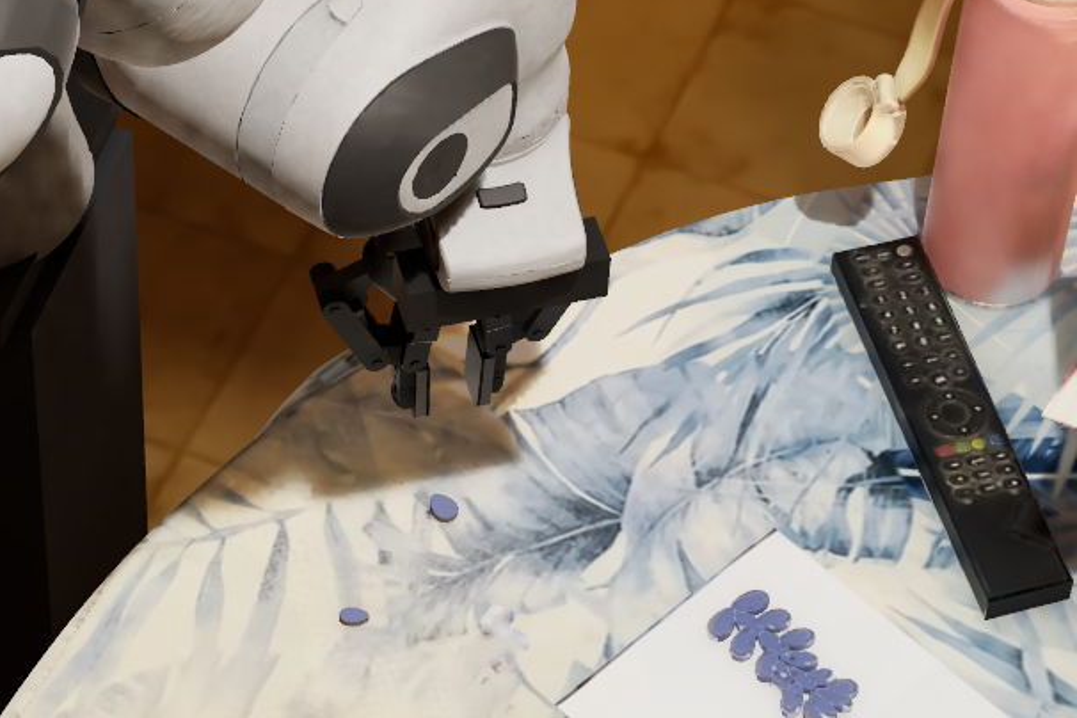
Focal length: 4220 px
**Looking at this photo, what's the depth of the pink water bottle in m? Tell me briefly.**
The distance between the lens and the pink water bottle is 1.93 m.

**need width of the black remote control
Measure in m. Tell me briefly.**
The real-world width of the black remote control is close to 0.05 m.

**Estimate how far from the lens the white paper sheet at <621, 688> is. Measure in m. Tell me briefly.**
The depth of the white paper sheet at <621, 688> is 1.92 m.

